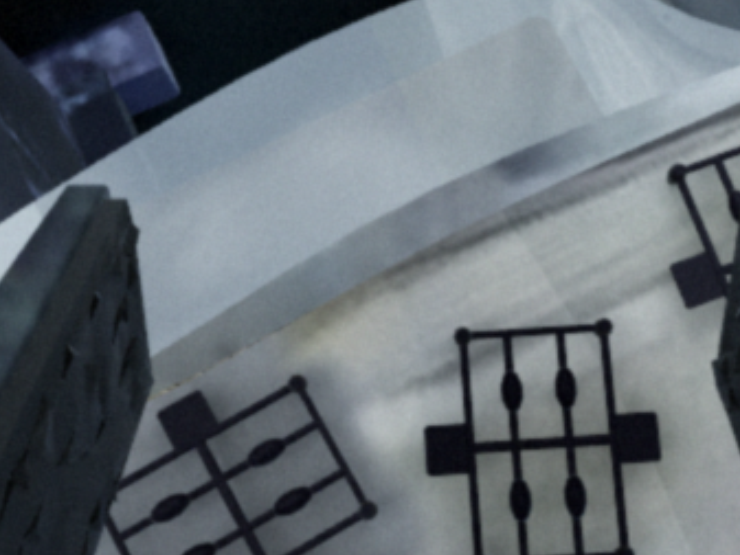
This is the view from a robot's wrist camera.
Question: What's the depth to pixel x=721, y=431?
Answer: Approximately 32.0 cm

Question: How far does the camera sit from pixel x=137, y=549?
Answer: Approximately 32.0 cm

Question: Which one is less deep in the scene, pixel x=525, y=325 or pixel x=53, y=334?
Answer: Pixel x=53, y=334

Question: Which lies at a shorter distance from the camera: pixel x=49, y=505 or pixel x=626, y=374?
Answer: Pixel x=49, y=505

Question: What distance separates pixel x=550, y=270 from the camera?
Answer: Approximately 32.9 cm

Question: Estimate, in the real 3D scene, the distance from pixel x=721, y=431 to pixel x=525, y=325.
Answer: Approximately 6.0 cm

